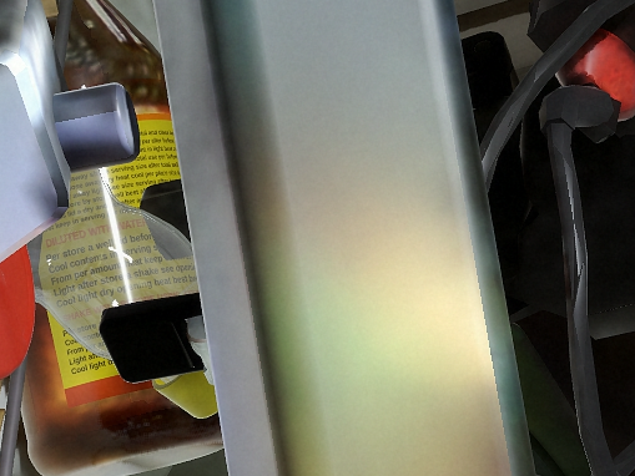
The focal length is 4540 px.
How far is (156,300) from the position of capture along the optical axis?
119.4 centimetres

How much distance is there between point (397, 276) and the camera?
526 mm

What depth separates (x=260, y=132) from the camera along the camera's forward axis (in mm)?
526

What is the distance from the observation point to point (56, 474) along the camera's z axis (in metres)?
1.413

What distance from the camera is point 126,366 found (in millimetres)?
1202

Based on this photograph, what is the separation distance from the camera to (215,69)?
531 millimetres

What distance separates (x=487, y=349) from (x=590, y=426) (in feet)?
1.638

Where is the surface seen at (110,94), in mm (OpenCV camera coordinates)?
(-25, -17, 541)

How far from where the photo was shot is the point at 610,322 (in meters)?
1.170

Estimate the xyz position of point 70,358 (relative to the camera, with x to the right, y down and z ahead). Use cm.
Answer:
(-7.6, 3.7, 139.8)

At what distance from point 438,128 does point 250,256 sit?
1.06 inches

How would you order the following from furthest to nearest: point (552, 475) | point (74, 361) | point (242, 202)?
point (552, 475), point (74, 361), point (242, 202)

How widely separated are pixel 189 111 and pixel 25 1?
0.024 metres

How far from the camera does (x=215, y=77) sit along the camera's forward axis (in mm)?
531

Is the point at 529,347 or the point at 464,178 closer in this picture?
the point at 464,178

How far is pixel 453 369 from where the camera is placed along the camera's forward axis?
1.721 ft

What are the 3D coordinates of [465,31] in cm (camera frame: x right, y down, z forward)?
(9.3, -13.0, 285.3)

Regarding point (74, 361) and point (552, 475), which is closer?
point (74, 361)

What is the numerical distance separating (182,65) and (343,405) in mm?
51

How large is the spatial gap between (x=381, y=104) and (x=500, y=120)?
0.486 meters

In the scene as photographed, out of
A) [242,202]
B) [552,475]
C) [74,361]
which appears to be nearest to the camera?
[242,202]
